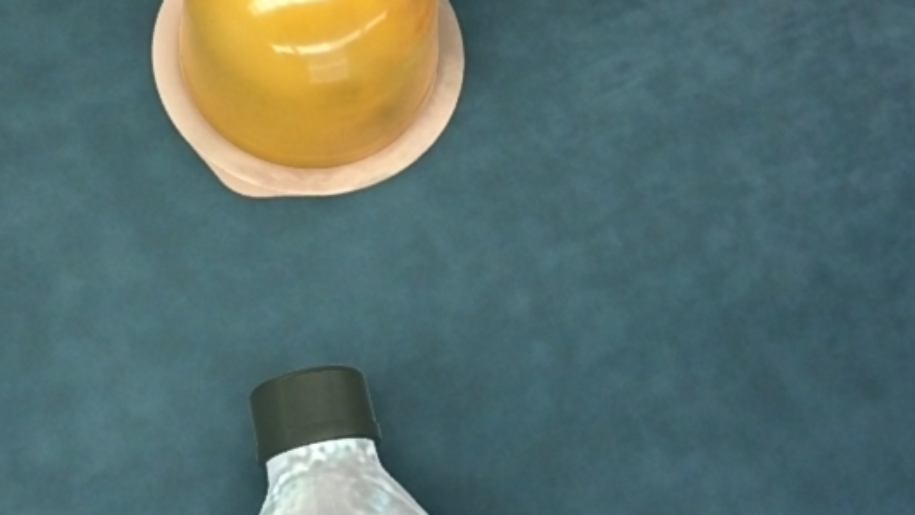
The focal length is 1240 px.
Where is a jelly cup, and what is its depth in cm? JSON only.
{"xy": [334, 0], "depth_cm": 31.2}
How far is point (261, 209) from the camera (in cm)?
35.3
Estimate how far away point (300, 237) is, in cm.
35.2
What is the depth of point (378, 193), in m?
0.36
